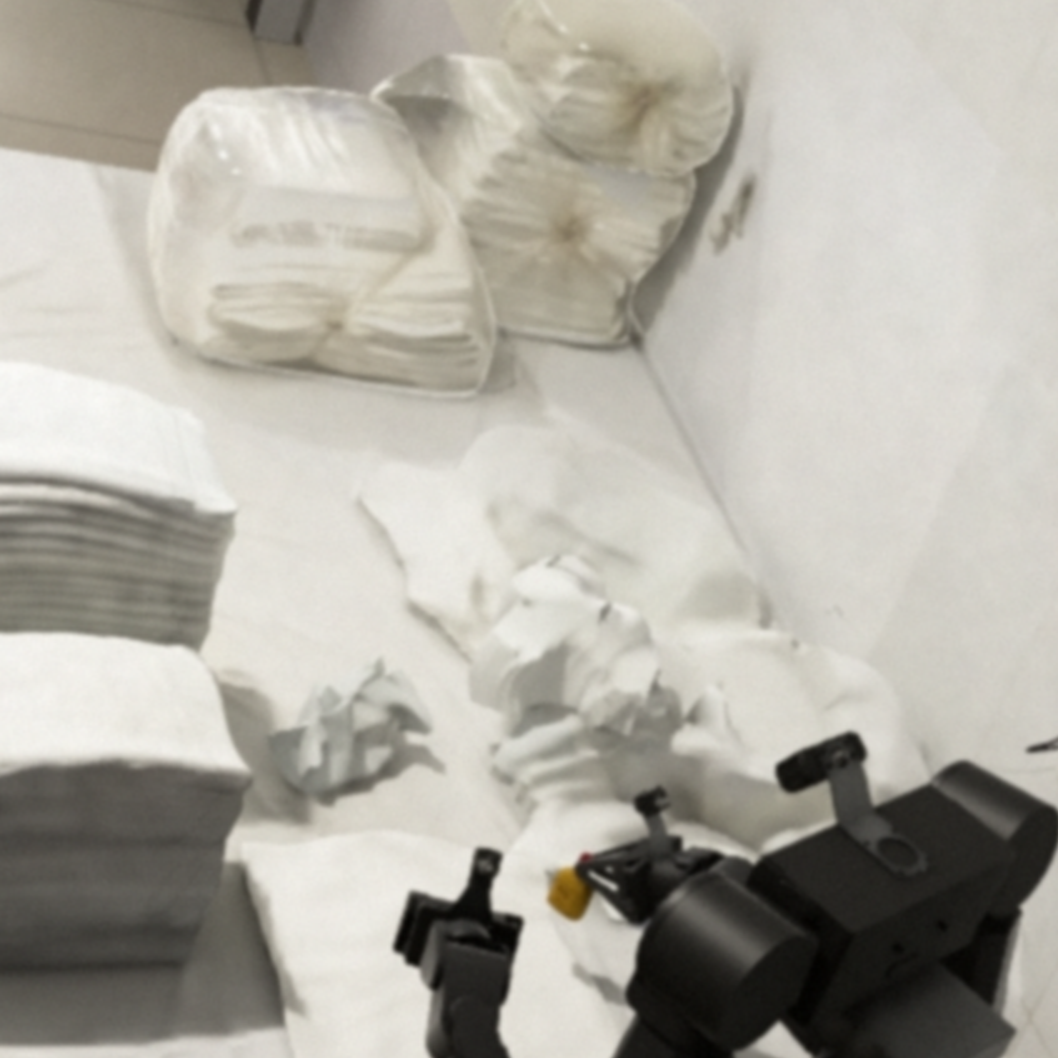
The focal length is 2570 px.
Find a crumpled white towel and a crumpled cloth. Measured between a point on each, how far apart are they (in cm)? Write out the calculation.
Crumpled white towel: pixel (591, 666), depth ~ 306.2 cm
Crumpled cloth: pixel (353, 709), depth ~ 302.2 cm
Offset across the image ~ 28.6 cm
Depth offset = 306.2 - 302.2 = 4.0 cm
Total distance = sqrt(offset across the image**2 + depth offset**2) = sqrt(28.6**2 + 4.0**2) = 28.9 cm
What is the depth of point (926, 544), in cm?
329.0
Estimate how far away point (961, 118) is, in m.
3.34
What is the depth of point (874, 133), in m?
3.57
